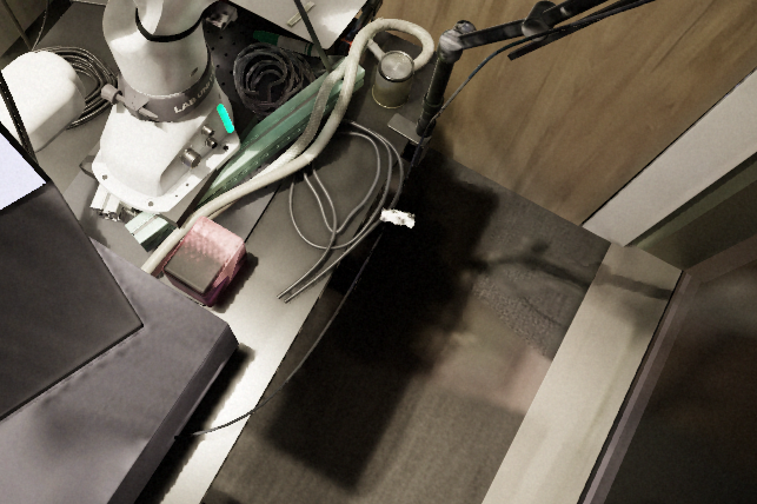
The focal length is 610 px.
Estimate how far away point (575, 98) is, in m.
1.39
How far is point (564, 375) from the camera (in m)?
1.67
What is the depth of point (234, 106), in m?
0.90
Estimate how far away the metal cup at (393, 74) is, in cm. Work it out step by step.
Actual span: about 8.9 cm
Opposite edges: (387, 108), (398, 50)
Span in pixels = sqrt((398 - 387)^2 + (108 - 50)^2) = 59 px
Distance from the camera = focal length * actual span / span in pixels = 610 * 8.9 / 59 = 92.0 cm
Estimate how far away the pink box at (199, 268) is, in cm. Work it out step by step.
Actual span: about 10.5 cm
Opposite edges: (184, 291), (227, 229)
Span in pixels = sqrt((227 - 184)^2 + (291 - 229)^2) = 75 px
Distance from the camera = focal length * actual span / span in pixels = 610 * 10.5 / 75 = 85.4 cm
